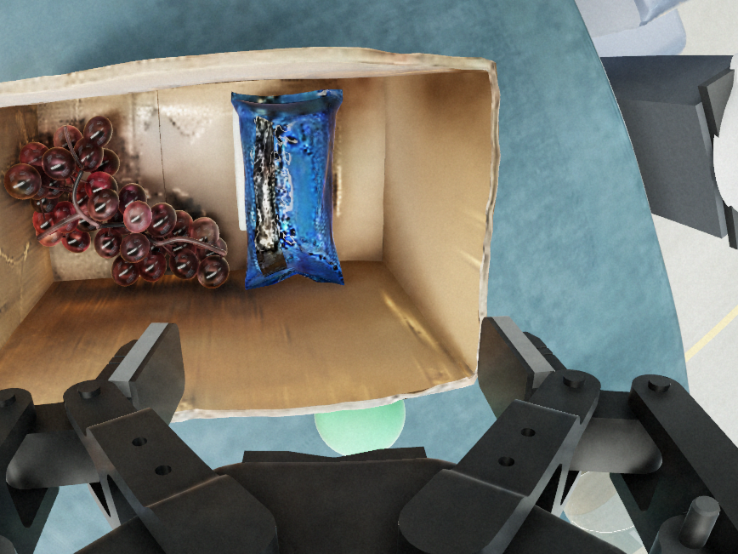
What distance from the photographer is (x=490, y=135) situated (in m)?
0.194

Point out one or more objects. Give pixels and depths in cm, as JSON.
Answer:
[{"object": "blue snack packet", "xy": [271, 159], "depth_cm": 26.7}, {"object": "dark red grapes", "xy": [129, 213], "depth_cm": 26.8}]

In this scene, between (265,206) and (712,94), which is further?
(712,94)

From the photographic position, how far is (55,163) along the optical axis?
249 mm

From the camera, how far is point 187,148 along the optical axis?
308 millimetres

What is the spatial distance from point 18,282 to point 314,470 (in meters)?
0.255

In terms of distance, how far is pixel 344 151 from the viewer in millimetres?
331

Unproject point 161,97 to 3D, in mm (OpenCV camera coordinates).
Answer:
(-125, -107, 293)

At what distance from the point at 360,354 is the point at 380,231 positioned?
0.127m

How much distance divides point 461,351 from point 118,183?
8.92 inches

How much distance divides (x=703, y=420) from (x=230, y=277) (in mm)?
286

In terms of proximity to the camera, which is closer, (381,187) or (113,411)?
(113,411)

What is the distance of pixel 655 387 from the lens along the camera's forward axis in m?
0.099

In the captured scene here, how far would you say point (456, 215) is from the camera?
231 millimetres

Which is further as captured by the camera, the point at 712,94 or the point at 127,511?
the point at 712,94

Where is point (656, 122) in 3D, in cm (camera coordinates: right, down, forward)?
(28.6, -14.7, 46.1)

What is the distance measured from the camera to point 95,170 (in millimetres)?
280

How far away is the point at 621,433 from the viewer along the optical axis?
0.101 meters
